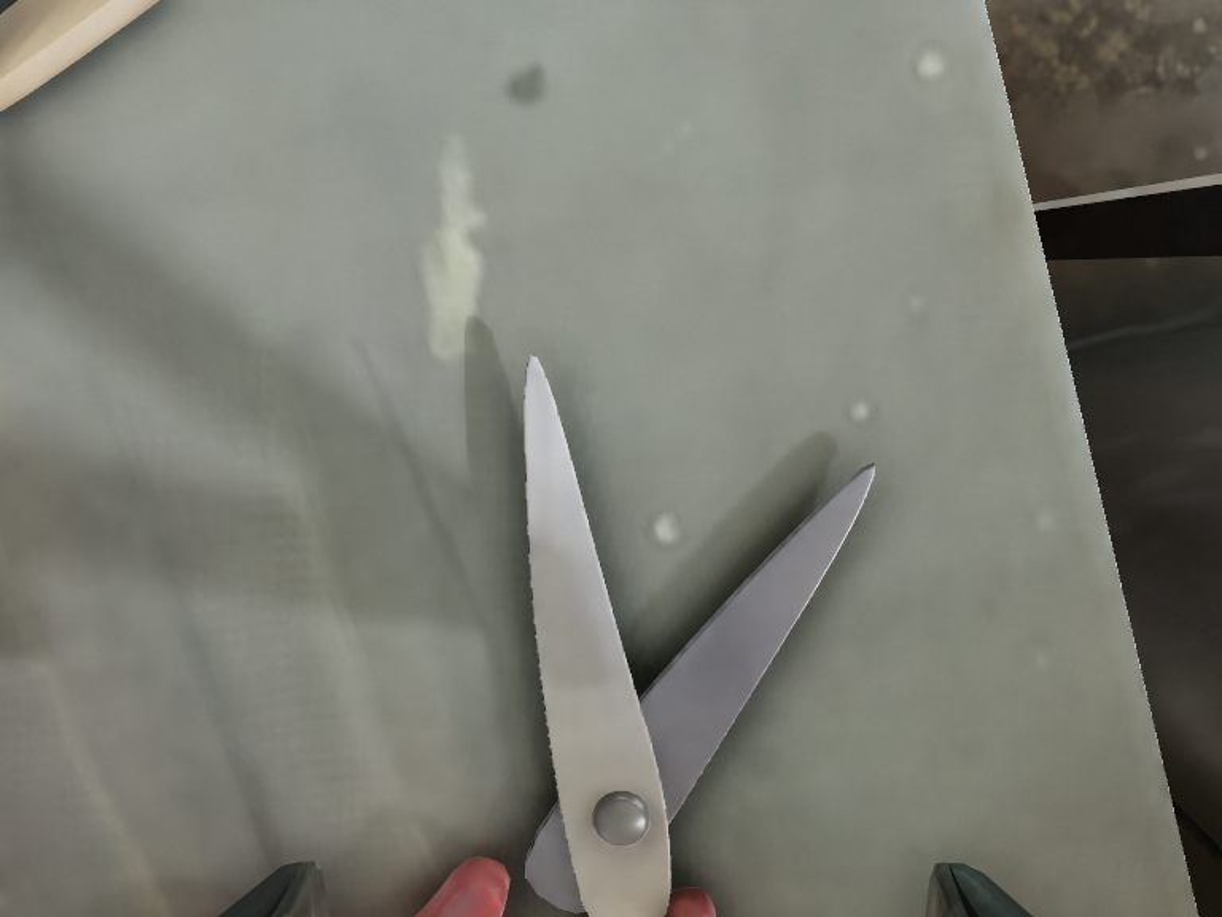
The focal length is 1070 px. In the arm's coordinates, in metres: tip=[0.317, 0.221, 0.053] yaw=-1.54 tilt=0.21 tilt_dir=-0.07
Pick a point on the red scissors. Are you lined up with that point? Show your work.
Red scissors: at (622, 830)
Where the gripper would land: (616, 802)
Offset right in the picture ~ 0.001 m
Offset up in the picture ~ -0.003 m
Picture right, in the arm's axes = (cos(yaw), sin(yaw)) = (cos(-1.54), sin(-1.54)) = (0.031, -1.000)
Picture up, in the arm's axes = (-sin(yaw), cos(yaw)) = (1.000, 0.031)
Move = offset right * picture right + offset up * picture up = 0.001 * (0.031, -1.000) + (-0.003) * (1.000, 0.031) = (-0.003, -0.001) m
Target = tip + move = (0.317, 0.221) + (-0.003, -0.001) = (0.314, 0.220) m
Distance to move = sqrt((-0.003)**2 + (-0.001)**2) = 0.003 m
Lined up (within 0.02 m)? 0.003 < 0.02, so yes
